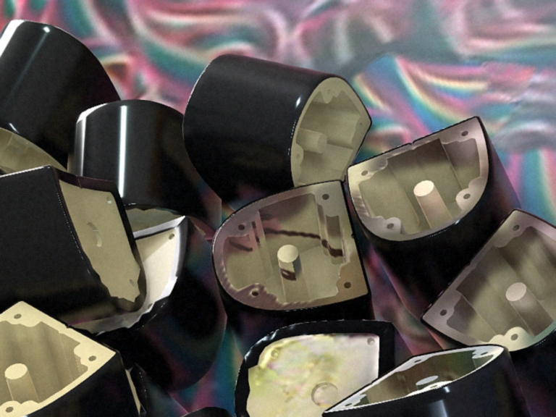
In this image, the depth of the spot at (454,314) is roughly 575 mm.
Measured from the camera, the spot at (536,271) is 591 mm away.
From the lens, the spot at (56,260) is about 580 mm away.
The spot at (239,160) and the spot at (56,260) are 82 mm apart.
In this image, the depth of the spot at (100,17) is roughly 740 mm.
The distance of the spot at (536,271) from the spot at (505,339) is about 42 mm.
